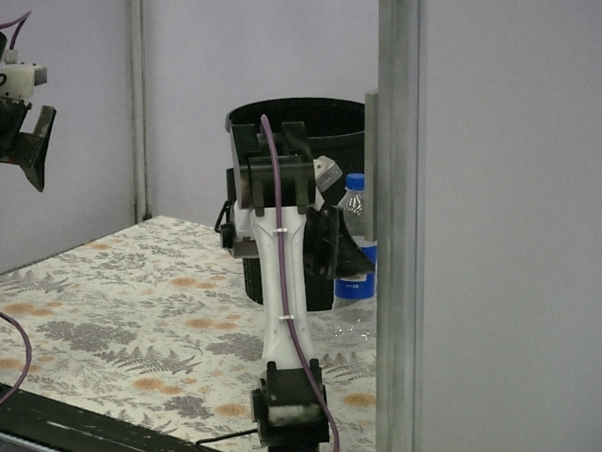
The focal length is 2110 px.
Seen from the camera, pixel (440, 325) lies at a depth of 206 cm.
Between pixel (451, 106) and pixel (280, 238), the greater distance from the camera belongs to pixel (280, 238).
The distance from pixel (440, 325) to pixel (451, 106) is 22 cm.
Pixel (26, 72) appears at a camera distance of 299 cm.
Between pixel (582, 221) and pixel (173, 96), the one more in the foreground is pixel (582, 221).
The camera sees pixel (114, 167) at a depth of 359 cm.
